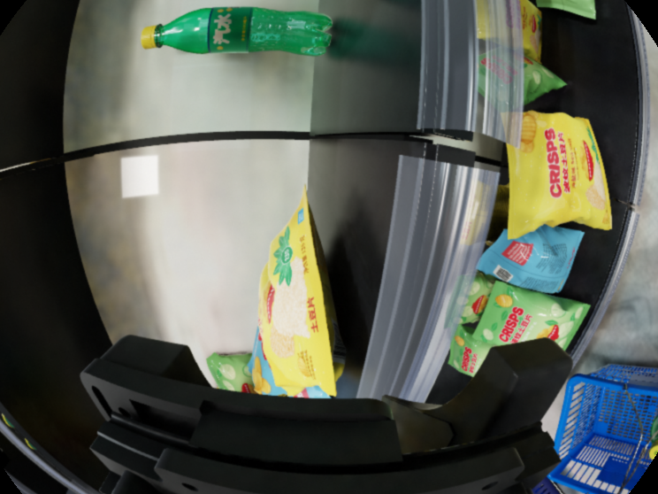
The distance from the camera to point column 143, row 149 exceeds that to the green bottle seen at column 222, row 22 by 10.4 centimeters.
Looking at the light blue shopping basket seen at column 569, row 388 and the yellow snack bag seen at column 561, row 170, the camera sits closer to the yellow snack bag.
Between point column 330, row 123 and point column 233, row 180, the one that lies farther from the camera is point column 233, row 180.
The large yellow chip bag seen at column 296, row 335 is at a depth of 21.7 centimeters.
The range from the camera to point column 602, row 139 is 25.5 centimeters.
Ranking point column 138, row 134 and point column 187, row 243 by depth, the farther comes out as point column 187, row 243.
